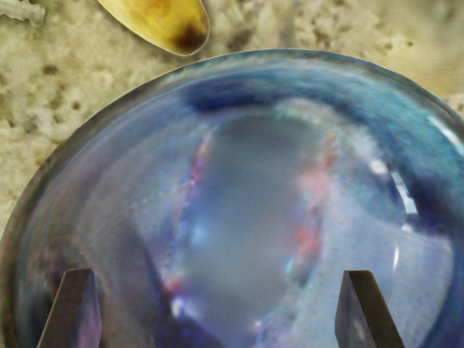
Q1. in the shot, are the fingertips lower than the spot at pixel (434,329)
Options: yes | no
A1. no

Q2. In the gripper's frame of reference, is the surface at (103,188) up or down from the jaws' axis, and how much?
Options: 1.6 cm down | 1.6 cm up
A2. 1.6 cm down

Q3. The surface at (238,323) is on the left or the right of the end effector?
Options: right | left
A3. right

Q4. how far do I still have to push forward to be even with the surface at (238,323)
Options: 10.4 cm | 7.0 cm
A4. 7.0 cm

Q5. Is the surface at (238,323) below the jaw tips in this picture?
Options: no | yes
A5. yes

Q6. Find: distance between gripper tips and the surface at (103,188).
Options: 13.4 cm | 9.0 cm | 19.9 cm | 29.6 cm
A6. 9.0 cm

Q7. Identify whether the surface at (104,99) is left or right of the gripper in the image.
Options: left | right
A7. left

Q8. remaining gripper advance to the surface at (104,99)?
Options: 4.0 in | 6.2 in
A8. 4.0 in

